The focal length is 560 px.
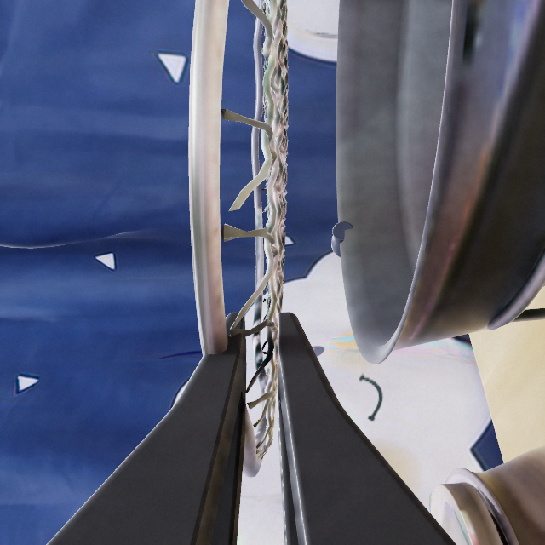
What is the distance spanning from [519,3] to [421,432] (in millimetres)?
468

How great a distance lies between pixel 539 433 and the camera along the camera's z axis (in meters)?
0.414

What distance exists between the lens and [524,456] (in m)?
0.245

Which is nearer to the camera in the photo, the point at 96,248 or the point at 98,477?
the point at 98,477

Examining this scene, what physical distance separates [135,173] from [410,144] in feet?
0.933

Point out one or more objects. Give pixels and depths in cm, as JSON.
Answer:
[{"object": "round wire grill", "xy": [204, 52], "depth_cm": 7.4}]

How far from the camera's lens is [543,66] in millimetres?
114

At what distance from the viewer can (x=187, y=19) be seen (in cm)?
41.3

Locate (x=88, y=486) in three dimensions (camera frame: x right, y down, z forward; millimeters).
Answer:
(-163, 190, 497)

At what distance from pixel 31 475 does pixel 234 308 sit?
0.263m

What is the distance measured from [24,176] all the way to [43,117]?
0.207 ft

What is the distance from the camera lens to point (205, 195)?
7.9 cm

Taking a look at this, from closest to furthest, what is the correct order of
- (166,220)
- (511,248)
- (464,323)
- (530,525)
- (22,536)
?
(511,248)
(464,323)
(530,525)
(22,536)
(166,220)

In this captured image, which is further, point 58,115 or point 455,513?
point 58,115

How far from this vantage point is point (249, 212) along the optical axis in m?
0.560

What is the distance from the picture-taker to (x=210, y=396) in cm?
8.1

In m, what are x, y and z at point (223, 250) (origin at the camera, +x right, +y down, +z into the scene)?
(-0.054, -0.024, 0.613)

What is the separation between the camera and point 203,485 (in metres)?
0.063
